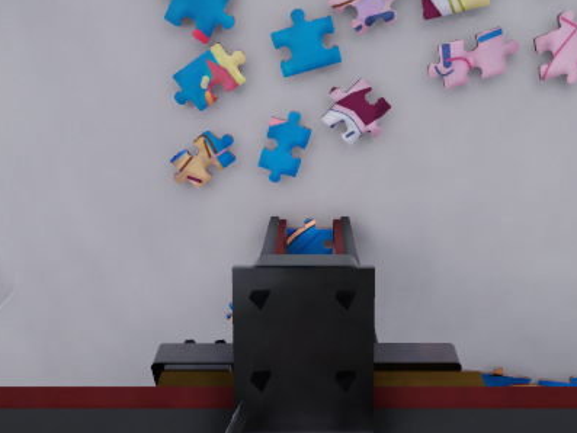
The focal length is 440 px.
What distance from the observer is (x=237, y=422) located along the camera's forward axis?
86 millimetres

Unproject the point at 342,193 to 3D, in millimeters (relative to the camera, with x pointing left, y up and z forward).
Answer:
(-21, 9, 170)

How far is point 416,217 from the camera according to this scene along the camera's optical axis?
174 millimetres

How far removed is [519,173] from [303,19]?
9.8 cm

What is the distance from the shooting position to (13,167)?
0.17 meters

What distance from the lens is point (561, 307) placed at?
195 millimetres

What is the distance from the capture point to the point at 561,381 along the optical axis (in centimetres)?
21.9

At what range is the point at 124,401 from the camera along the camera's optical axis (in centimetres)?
10.0

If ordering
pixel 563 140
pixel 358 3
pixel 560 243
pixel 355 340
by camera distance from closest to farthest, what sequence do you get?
pixel 355 340 → pixel 358 3 → pixel 563 140 → pixel 560 243

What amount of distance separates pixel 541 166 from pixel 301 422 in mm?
130

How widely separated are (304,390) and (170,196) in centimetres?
11.0

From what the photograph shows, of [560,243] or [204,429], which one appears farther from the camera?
[560,243]

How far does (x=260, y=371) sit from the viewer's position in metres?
0.09

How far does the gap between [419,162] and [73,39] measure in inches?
4.98

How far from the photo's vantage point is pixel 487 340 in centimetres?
20.9

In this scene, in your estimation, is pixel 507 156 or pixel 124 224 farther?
pixel 124 224

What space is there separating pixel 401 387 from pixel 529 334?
0.14 m

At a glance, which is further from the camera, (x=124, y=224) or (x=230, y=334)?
(x=230, y=334)

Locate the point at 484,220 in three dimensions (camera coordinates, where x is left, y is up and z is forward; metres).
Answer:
(-0.079, -0.001, 0.173)

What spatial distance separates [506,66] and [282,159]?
0.08 meters

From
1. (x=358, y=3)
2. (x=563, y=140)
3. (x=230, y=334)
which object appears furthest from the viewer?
(x=230, y=334)

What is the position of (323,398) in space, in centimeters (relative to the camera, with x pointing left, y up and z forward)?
(-0.7, -3.5, 8.7)

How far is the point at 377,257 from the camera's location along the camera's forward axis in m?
0.19
